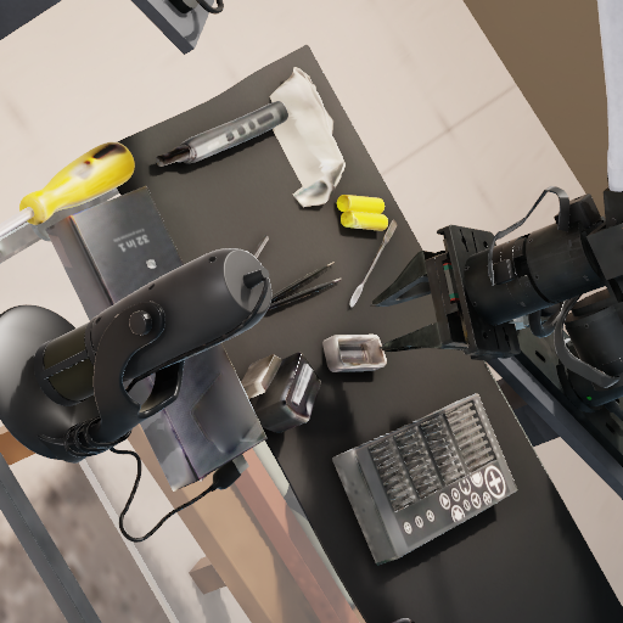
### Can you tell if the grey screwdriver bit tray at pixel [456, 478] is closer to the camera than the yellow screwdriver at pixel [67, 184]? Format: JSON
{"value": false}

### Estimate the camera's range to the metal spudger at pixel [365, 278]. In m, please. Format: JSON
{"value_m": 1.68}

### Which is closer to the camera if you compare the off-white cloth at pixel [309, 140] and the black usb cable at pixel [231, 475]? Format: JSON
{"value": "black usb cable"}

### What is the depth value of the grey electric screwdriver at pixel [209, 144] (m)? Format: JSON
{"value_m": 1.56}

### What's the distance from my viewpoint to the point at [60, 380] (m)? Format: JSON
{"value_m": 1.32}

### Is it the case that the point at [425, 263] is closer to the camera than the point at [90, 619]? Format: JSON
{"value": true}

